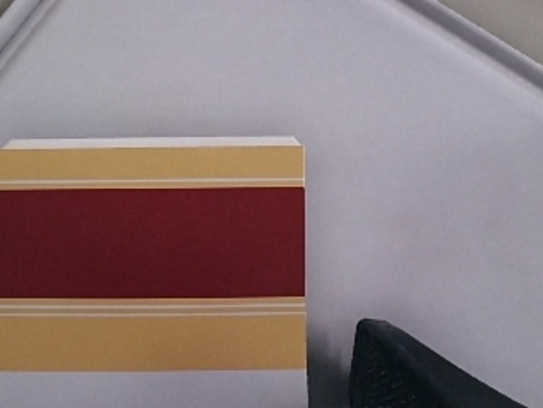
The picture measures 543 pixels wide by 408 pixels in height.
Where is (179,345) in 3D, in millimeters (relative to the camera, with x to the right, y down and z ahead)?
(-17, 26, 90)

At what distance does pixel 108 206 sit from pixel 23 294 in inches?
0.89

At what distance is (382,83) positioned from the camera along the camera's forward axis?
14.1 cm

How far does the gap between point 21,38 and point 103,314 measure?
0.09 m

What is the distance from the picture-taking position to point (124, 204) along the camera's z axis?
0.09 meters

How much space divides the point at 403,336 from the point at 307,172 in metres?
0.05

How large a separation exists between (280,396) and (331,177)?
0.06 meters

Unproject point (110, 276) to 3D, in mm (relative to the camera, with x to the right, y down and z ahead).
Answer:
(-30, 14, 90)

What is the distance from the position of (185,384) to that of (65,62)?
0.09m

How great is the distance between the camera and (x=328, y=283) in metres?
0.13

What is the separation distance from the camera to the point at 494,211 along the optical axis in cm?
13.7

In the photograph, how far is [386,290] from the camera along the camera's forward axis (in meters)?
0.13

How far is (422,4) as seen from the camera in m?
0.16

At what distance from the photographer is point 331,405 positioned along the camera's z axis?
121 millimetres

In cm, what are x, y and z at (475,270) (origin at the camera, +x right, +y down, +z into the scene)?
(4.9, 1.7, 13.3)

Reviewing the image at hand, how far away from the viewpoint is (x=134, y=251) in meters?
0.09

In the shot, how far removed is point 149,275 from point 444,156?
0.277 ft

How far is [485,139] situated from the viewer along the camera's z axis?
14.1 cm
